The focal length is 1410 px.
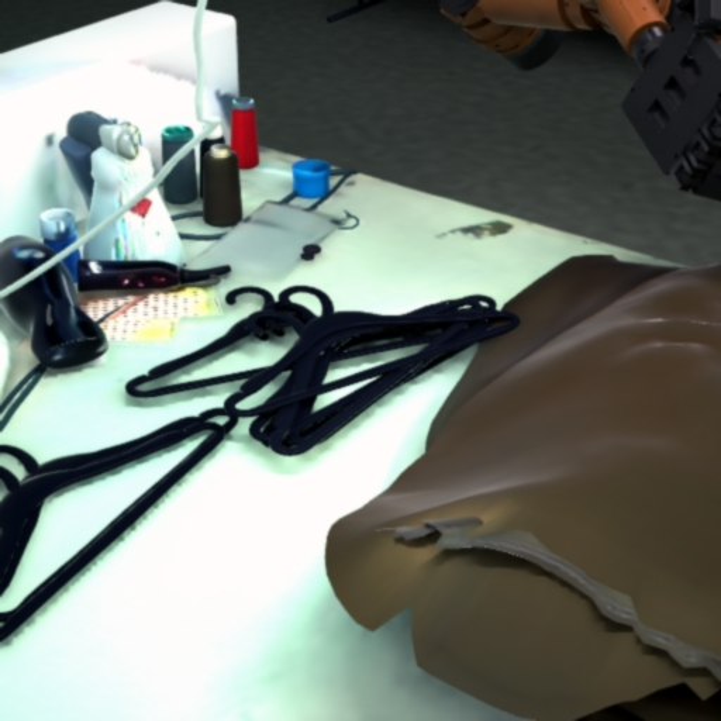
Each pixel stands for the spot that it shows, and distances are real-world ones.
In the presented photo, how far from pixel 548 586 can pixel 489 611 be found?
0.152 ft

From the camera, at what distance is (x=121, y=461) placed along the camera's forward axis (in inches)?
51.95

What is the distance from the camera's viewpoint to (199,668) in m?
1.09

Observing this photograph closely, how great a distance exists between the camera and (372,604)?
3.263 ft

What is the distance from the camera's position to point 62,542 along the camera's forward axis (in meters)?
1.23

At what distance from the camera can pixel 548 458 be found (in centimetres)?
114.2

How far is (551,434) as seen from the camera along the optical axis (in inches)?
47.05

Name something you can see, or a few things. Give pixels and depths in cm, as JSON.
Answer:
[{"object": "hair dryer", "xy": [40, 299], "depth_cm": 150.1}, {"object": "flat grey rectangle", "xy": [254, 258], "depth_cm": 170.8}, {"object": "brown garment", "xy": [533, 642], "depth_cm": 96.6}, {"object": "black hanger", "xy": [17, 502], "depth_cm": 126.1}]

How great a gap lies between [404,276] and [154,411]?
0.40m

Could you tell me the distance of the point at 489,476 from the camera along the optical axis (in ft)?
3.78

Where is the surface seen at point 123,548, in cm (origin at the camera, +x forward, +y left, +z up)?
(122.2, 20.6, -16.3)

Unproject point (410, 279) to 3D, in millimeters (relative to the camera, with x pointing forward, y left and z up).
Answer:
(1678, -60, 97)

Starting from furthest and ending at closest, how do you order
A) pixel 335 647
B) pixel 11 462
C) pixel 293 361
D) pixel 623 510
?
pixel 293 361, pixel 11 462, pixel 335 647, pixel 623 510

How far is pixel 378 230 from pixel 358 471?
0.55 meters

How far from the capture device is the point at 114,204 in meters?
1.62

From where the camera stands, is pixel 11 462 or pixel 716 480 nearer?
pixel 716 480

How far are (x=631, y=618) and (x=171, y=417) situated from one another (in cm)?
58.9

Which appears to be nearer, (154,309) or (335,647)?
(335,647)
